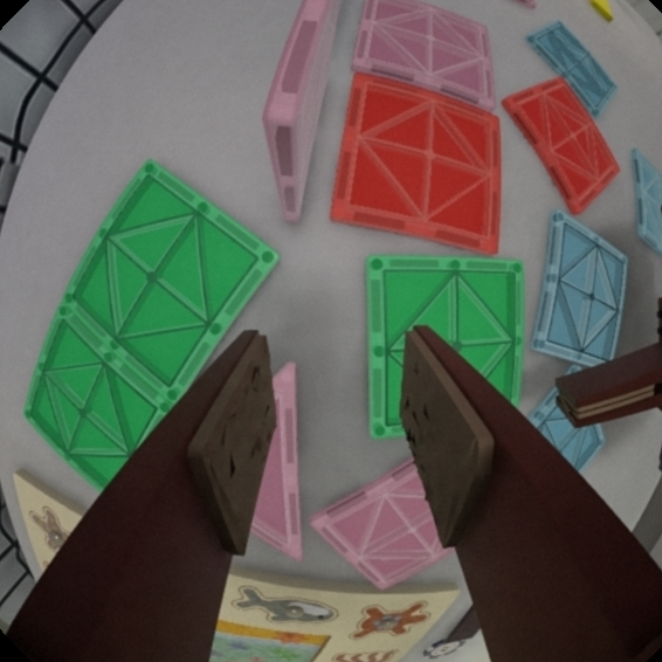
For this image, determine the depth of pixel (633, 353).
a: 1.6 inches
b: 2.4 inches
c: 3.5 inches
Answer: c
Estimate the distance that separates the pink square tile at (294, 85) and the green square at (165, 239).
a: 5.8 inches
b: 9.6 inches
c: 2.0 inches
d: 3.4 inches
Answer: d
Now find how far the wooden animal puzzle board at (238, 633) is from pixel (256, 635). Measure in inches.
Answer: 0.5 inches
Looking at this photo, is the green square at (165, 239) farther from the camera than the pink square tile at (294, 85)?
a: No
b: Yes
Answer: b
